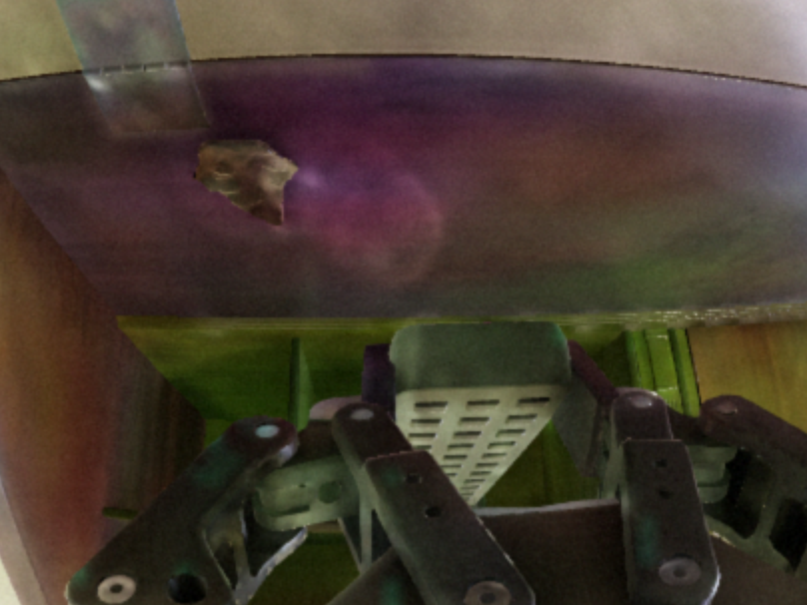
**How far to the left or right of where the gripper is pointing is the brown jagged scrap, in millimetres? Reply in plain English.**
The left/right displacement of the brown jagged scrap relative to the tool tip is 74 mm left.

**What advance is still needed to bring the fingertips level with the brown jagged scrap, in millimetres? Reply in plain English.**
The forward distance from the fingertips along the approach axis to the brown jagged scrap is 100 mm.

